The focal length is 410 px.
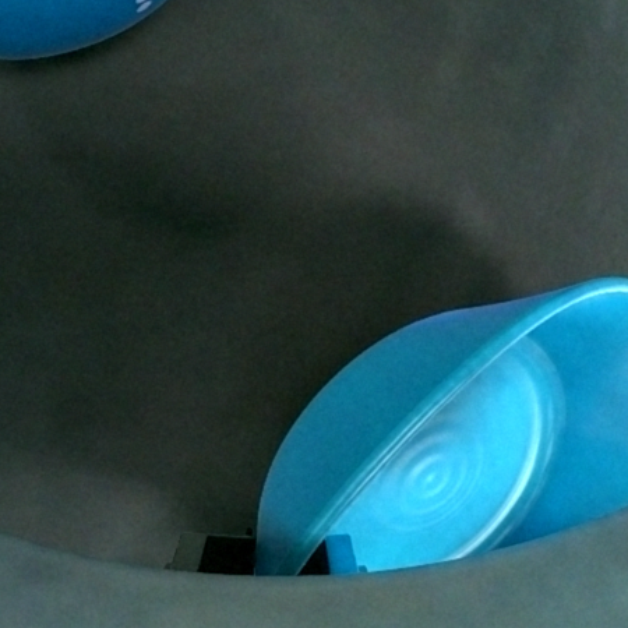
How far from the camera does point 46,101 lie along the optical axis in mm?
69

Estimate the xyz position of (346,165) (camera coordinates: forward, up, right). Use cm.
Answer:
(9.3, 3.5, 0.8)

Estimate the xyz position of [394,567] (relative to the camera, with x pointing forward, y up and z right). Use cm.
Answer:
(10.9, -7.8, 2.6)

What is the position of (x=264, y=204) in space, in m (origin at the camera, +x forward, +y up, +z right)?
(0.089, 0.025, -0.011)

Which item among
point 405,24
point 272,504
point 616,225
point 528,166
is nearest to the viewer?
point 272,504

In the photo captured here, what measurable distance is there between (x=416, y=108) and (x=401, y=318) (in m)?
0.056

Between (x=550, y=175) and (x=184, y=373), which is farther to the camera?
(x=550, y=175)

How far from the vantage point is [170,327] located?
3.48 inches

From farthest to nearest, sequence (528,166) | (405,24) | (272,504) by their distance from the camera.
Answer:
1. (528,166)
2. (405,24)
3. (272,504)

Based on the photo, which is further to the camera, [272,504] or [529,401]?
[529,401]

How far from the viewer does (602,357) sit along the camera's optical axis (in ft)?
0.290

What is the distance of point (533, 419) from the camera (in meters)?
0.115

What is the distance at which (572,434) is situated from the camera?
0.109m

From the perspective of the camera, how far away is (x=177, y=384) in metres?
0.092

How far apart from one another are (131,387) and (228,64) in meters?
0.079

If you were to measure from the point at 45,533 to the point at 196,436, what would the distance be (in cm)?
5.9

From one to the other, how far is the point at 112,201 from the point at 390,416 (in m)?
0.071

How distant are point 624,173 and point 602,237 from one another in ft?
0.111

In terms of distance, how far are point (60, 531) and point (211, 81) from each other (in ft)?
0.413

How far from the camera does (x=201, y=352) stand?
9.2 cm

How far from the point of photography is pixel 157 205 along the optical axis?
0.082m

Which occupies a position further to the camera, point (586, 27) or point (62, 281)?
point (586, 27)

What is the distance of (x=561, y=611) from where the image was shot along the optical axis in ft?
0.056
